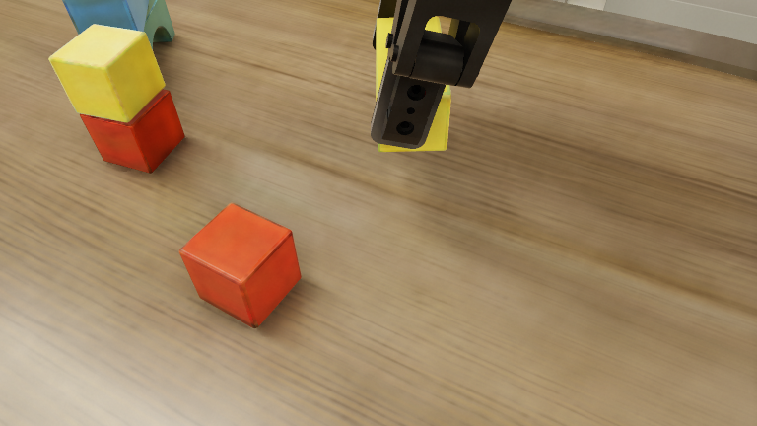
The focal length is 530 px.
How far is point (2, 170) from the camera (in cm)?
26.2
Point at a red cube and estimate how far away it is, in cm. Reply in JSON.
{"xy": [242, 276], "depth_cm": 18.2}
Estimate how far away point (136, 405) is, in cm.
18.2
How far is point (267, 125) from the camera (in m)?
0.285
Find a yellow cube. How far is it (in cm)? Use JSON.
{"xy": [128, 75], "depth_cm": 23.2}
